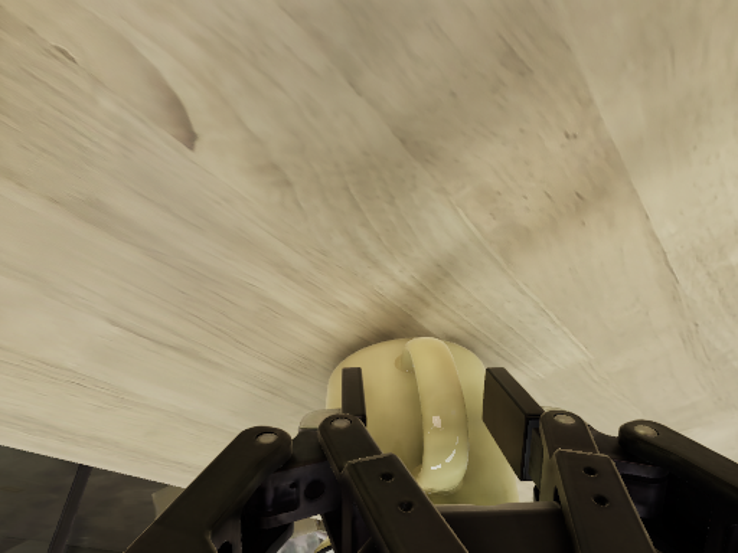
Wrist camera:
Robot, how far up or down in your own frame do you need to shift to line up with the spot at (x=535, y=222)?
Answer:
Up by 6.1 cm
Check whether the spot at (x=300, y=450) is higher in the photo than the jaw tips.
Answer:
No
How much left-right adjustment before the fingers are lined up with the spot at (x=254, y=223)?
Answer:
Left by 6.0 cm
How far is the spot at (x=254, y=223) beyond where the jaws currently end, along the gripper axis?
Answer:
1.0 cm
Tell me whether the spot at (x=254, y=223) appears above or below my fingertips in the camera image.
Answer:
Above
